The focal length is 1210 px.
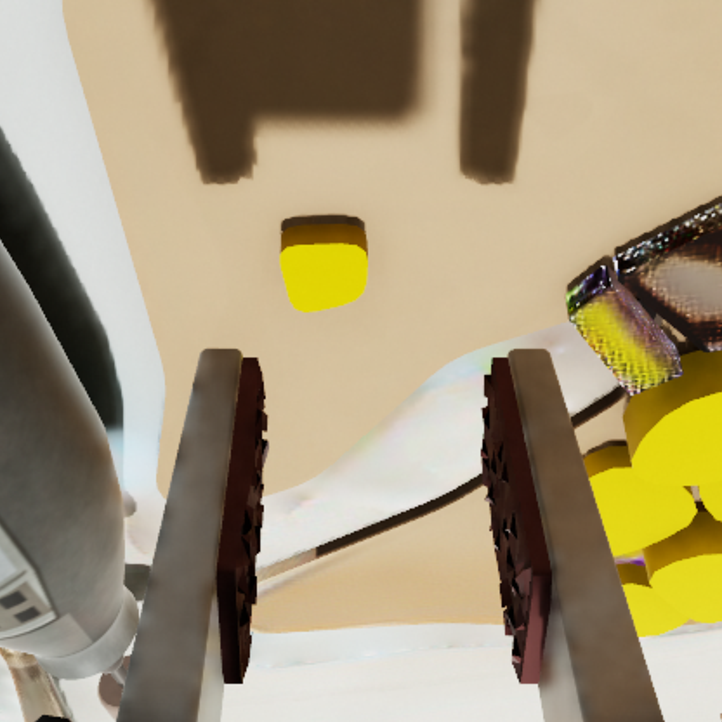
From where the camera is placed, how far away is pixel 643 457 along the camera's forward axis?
0.693 ft

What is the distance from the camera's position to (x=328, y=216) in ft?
0.60

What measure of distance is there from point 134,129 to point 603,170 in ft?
0.22

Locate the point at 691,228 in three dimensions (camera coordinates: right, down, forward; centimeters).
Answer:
(5.0, -2.0, 18.3)

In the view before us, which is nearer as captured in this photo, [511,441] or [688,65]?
[511,441]

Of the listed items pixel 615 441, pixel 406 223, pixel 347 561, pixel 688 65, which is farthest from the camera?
pixel 347 561

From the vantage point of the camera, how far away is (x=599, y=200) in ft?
0.59

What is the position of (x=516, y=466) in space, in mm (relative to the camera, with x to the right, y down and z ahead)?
(17, 12, 137)

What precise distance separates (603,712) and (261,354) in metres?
0.11

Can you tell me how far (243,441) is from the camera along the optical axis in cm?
14.0

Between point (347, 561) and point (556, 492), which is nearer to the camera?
point (556, 492)

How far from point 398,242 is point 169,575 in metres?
0.08

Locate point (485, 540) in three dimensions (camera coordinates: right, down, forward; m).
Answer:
(0.025, 0.037, 0.248)

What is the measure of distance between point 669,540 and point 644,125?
9.9 centimetres

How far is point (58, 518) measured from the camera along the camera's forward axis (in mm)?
186

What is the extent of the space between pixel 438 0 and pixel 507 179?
32 mm

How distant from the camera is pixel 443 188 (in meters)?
0.18

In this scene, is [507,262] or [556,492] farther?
[507,262]

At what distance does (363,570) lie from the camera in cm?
25.6

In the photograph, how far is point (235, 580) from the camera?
0.12m

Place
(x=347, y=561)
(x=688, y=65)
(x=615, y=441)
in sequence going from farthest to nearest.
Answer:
(x=347, y=561), (x=615, y=441), (x=688, y=65)

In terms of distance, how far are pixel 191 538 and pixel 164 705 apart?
0.070 feet

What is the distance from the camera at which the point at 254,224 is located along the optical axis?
184 millimetres
